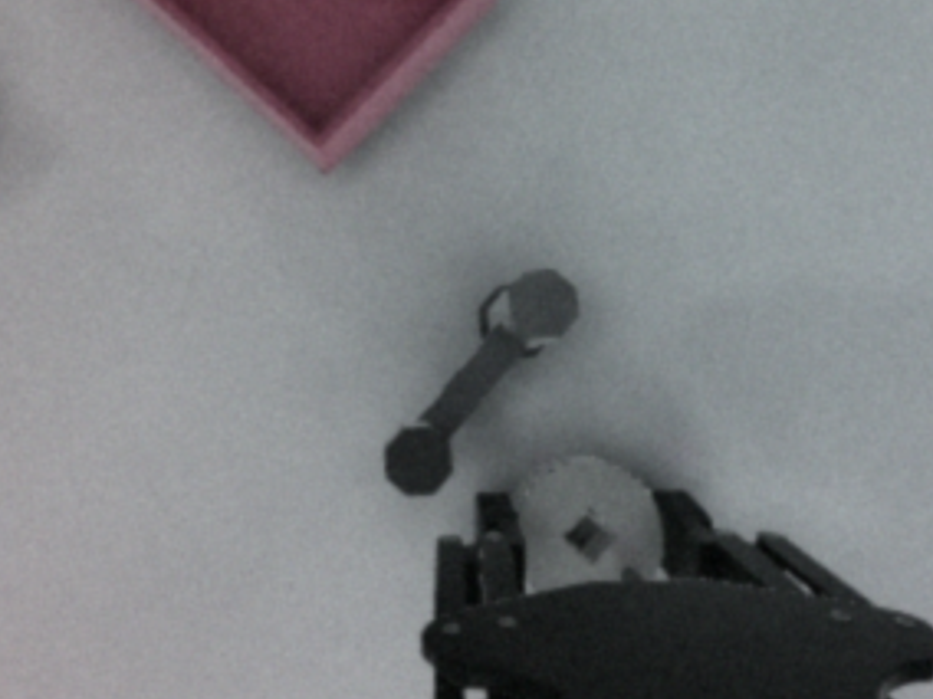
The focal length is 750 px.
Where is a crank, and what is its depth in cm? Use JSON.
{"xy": [412, 470], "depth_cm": 15.2}
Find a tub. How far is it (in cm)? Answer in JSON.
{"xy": [284, 18], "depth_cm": 22.1}
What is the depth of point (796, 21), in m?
0.227
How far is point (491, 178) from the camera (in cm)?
22.0
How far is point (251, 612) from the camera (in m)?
0.202
